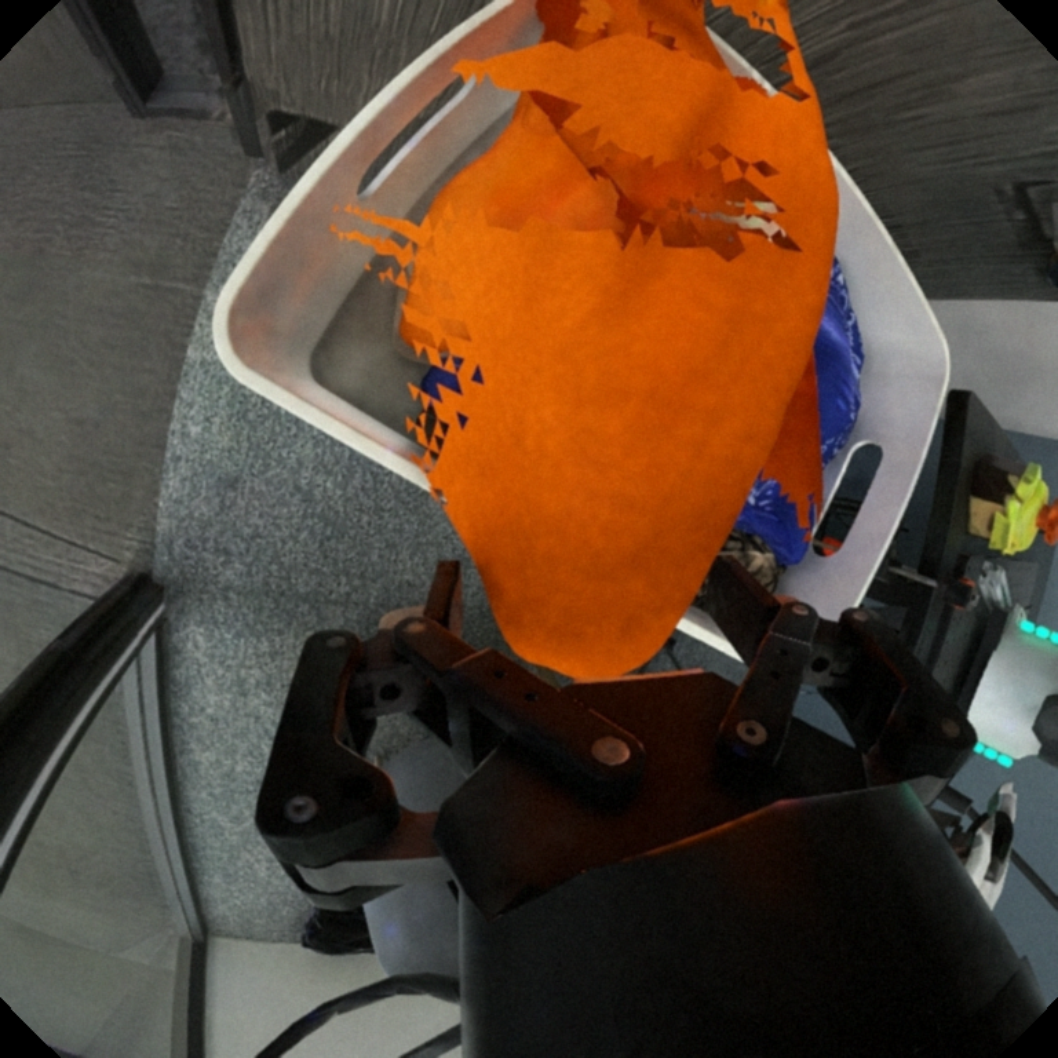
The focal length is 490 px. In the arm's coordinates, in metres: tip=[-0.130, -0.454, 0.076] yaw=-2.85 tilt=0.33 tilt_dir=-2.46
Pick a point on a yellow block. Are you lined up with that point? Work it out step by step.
Yellow block: pixel (1011, 525)
Spot straight below the gripper: (575, 560)
Error right in the picture ≈ 0.422 m
Error up in the picture ≈ -0.009 m (measured in the arm's xy plane; from this camera angle, the point appears above the landing spot)
Picture right, in the arm's axes = (cos(yaw), sin(yaw)) = (cos(-2.85), sin(-2.85)) = (-0.958, -0.287)
Picture up, in the arm's axes = (-sin(yaw), cos(yaw)) = (0.287, -0.958)
Move = error right × picture right + error up × picture up = 0.422 × (-0.958, -0.287) + (-0.009) × (0.287, -0.958) = (-0.407, -0.112) m
Target = tip + move = (-0.130, -0.454) + (-0.407, -0.112) = (-0.537, -0.566) m
Distance to move = √((-0.407)² + (-0.112)²) = 0.422 m
Lined up (within 0.02 m)? 0.422 ≥ 0.02, so no
